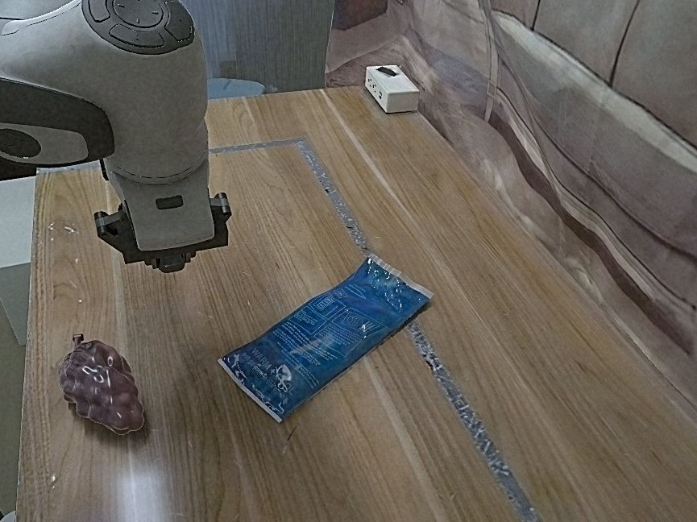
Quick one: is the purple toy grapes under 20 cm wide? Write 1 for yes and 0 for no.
1
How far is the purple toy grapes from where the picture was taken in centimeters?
Roughly 69.5 cm
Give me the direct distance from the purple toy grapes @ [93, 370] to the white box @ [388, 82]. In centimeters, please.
Roughly 89.1 cm
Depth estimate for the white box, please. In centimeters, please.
Roughly 133.8 cm
